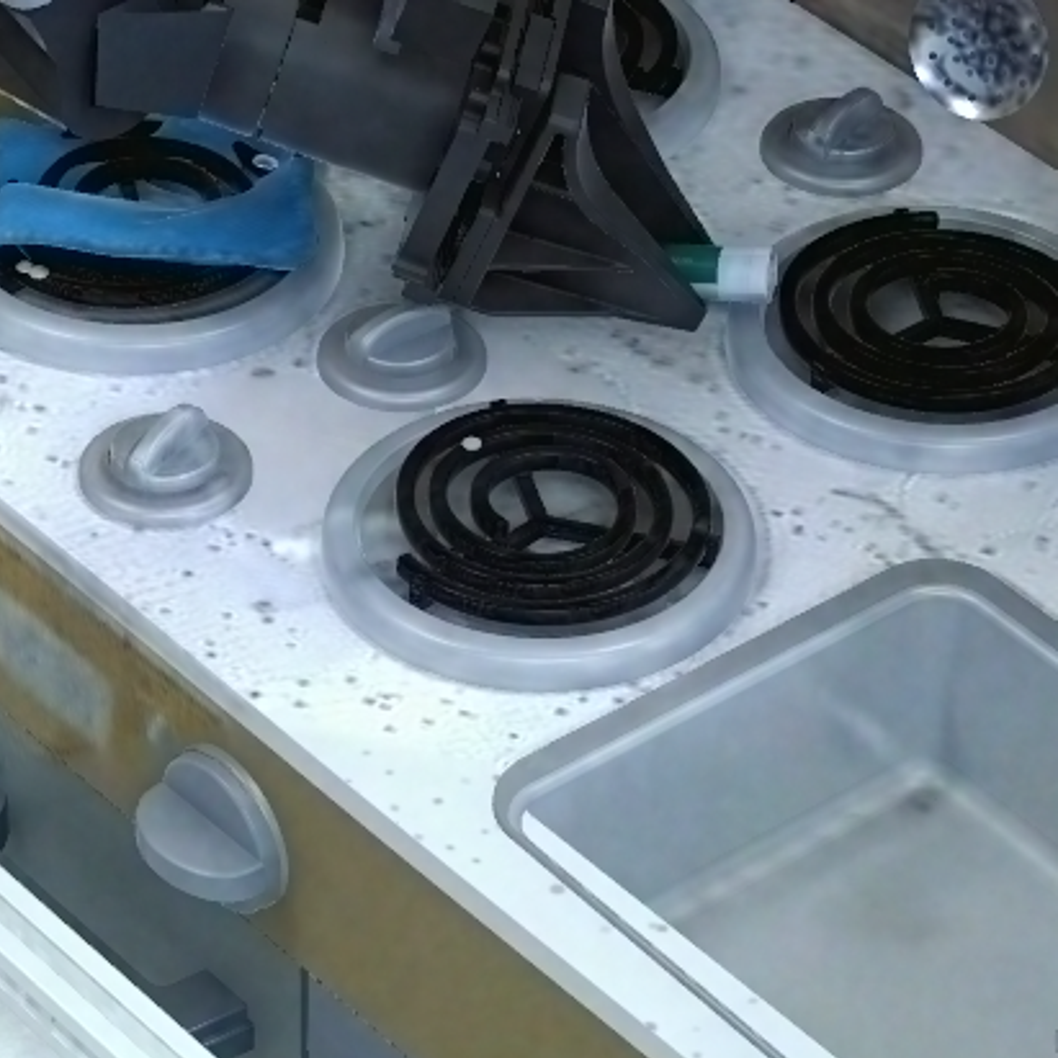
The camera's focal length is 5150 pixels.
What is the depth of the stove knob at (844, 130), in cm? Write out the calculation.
Real size ≈ 3.5 cm
Edges: (793, 146), (890, 116)
Apparent size = √((890 − 793)² + (146 − 116)²) = 102 px
Distance from the camera = focal length × real size / apparent size = 5150 × 3.5 / 102 = 176.7 cm
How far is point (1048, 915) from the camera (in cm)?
154.7
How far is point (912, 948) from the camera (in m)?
1.537
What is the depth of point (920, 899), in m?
1.553
